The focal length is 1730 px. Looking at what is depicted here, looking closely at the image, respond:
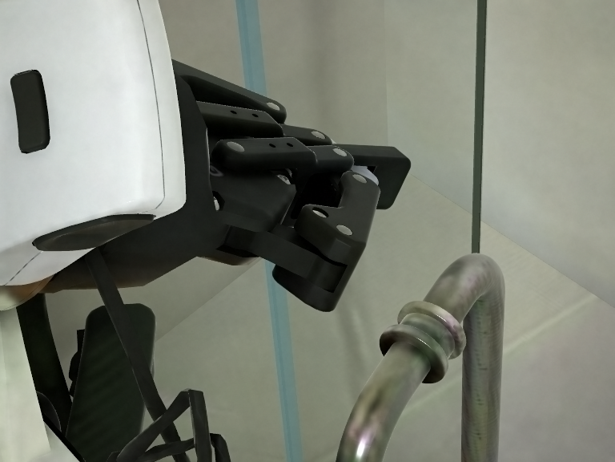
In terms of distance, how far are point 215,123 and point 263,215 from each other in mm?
48

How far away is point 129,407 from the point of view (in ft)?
4.059

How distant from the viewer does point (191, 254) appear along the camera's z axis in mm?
533

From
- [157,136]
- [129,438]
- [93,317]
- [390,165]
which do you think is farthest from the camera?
[93,317]

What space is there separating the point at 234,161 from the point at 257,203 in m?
0.018

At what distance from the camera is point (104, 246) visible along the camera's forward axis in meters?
0.504

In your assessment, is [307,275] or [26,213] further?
[307,275]

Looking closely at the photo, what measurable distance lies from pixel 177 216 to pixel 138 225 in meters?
0.062

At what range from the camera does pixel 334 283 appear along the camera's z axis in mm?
546

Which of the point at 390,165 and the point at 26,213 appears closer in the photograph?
the point at 26,213

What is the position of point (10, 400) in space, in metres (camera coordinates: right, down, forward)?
(-0.087, 0.050, 0.506)

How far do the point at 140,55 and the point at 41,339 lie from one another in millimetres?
853

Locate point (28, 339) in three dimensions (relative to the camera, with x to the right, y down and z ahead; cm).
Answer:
(-20.5, 8.0, 126.8)

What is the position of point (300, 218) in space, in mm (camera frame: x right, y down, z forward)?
(-2, -4, 545)

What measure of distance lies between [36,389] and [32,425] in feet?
2.643

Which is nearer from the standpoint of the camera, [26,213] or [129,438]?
[26,213]

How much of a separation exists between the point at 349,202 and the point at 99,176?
142 millimetres

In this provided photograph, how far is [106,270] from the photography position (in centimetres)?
50.1

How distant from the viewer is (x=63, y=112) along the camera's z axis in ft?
1.455

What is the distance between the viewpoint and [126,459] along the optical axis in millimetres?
463

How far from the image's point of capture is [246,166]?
554mm

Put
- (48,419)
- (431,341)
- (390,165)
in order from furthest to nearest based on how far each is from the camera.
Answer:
(431,341) > (390,165) > (48,419)

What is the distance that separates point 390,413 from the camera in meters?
0.700
